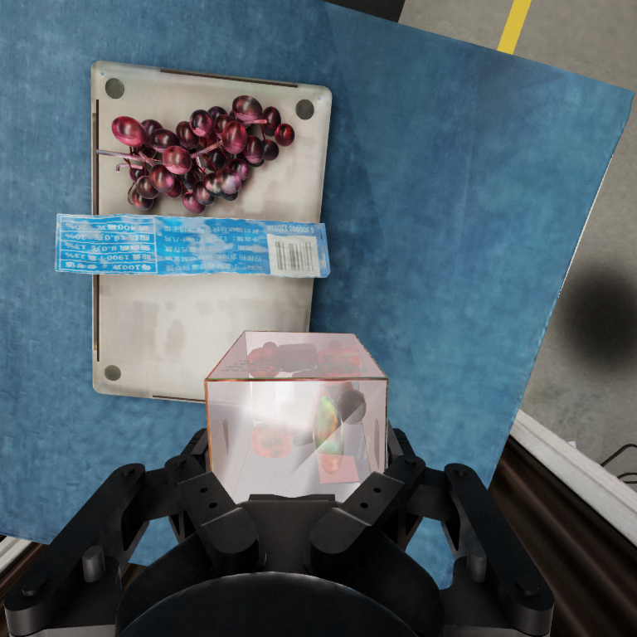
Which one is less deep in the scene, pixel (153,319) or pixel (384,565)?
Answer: pixel (384,565)
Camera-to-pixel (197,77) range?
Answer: about 29 cm
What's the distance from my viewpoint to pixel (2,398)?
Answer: about 35 cm
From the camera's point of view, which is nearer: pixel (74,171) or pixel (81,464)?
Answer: pixel (74,171)
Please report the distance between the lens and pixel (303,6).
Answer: about 28 cm
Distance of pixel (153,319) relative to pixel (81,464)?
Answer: about 19 cm
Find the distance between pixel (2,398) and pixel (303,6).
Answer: about 47 cm
